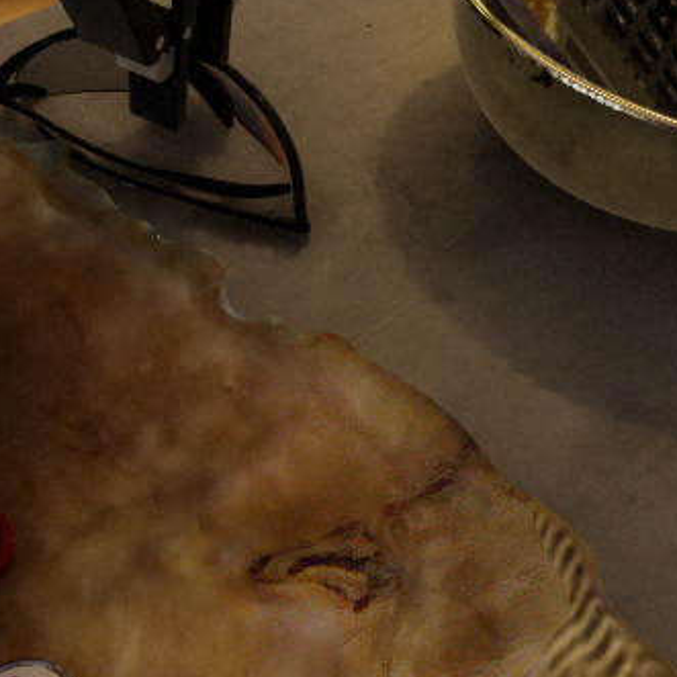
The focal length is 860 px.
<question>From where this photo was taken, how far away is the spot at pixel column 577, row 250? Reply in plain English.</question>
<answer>Around 327 millimeters.</answer>
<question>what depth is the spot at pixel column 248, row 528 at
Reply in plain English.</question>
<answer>About 202 millimeters from the camera.</answer>
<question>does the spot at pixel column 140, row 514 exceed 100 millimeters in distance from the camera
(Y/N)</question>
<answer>Y</answer>
